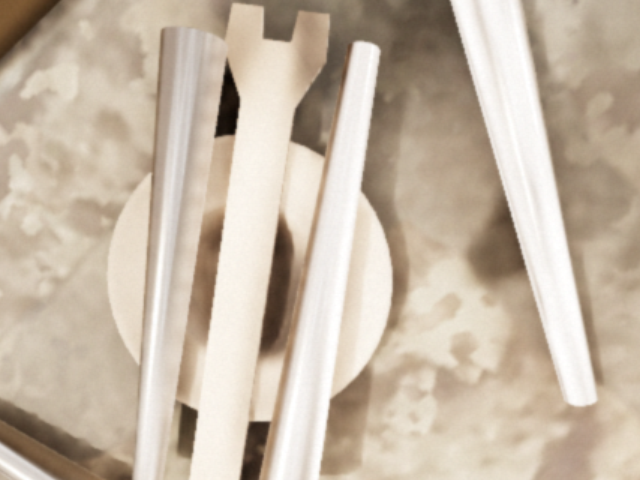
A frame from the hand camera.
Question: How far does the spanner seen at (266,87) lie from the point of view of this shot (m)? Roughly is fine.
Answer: 0.15 m

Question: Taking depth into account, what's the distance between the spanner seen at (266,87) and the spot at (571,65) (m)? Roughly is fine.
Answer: 0.10 m

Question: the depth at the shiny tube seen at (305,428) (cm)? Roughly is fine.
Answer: 14 cm

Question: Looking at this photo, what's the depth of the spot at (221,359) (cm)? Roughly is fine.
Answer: 16 cm

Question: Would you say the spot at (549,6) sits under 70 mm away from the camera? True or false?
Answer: false

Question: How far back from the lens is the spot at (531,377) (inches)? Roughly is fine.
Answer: 7 in

